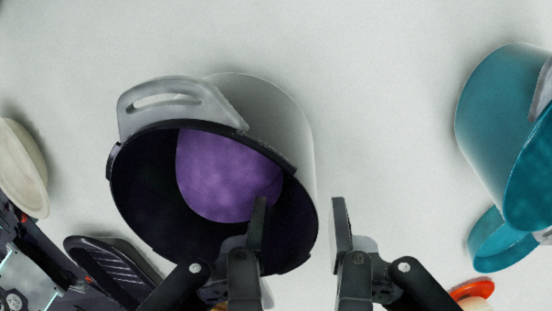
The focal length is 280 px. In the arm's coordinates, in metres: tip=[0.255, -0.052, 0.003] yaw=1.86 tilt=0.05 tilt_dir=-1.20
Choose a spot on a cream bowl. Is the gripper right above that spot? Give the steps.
Cream bowl: pixel (1, 144)
Where the gripper would land: (302, 149)
Offset right in the picture: about -0.400 m
Offset up in the picture: about -0.018 m
Picture right, in the arm's axes = (cos(yaw), sin(yaw)) = (cos(1.86), sin(1.86)) = (-0.285, 0.958)
Picture up, in the arm's axes = (-sin(yaw), cos(yaw)) = (-0.958, -0.285)
Move = offset right * picture right + offset up * picture up = -0.400 * (-0.285, 0.958) + (-0.018) * (-0.958, -0.285) = (0.131, -0.378) m
Goal = tip + move = (0.255, -0.052) + (0.131, -0.378) = (0.386, -0.430) m
Distance to move = sqrt(0.131^2 + (-0.378)^2) = 0.400 m
Lined up (within 0.02 m)? 0.400 >= 0.02, so no
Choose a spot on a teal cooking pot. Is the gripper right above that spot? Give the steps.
Teal cooking pot: pixel (540, 130)
Where the gripper would land: (302, 149)
Offset right in the picture: about 0.211 m
Offset up in the picture: about 0.021 m
Picture right, in the arm's axes = (cos(yaw), sin(yaw)) = (cos(1.86), sin(1.86)) = (-0.285, 0.958)
Picture up, in the arm's axes = (-sin(yaw), cos(yaw)) = (-0.958, -0.285)
Move = offset right * picture right + offset up * picture up = 0.211 * (-0.285, 0.958) + 0.021 * (-0.958, -0.285) = (-0.080, 0.196) m
Goal = tip + move = (0.255, -0.052) + (-0.080, 0.196) = (0.175, 0.144) m
Distance to move = sqrt((-0.080)^2 + 0.196^2) = 0.212 m
Lined up (within 0.02 m)? 0.212 >= 0.02, so no
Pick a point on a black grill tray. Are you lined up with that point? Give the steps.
Black grill tray: pixel (128, 277)
Where the gripper would land: (302, 149)
Offset right in the picture: about -0.261 m
Offset up in the picture: about -0.249 m
Picture right, in the arm's axes = (cos(yaw), sin(yaw)) = (cos(1.86), sin(1.86)) = (-0.285, 0.958)
Picture up, in the arm's axes = (-sin(yaw), cos(yaw)) = (-0.958, -0.285)
Move = offset right * picture right + offset up * picture up = -0.261 * (-0.285, 0.958) + (-0.249) * (-0.958, -0.285) = (0.313, -0.179) m
Goal = tip + move = (0.255, -0.052) + (0.313, -0.179) = (0.568, -0.231) m
Distance to move = sqrt(0.313^2 + (-0.179)^2) = 0.361 m
Lined up (within 0.02 m)? 0.361 >= 0.02, so no
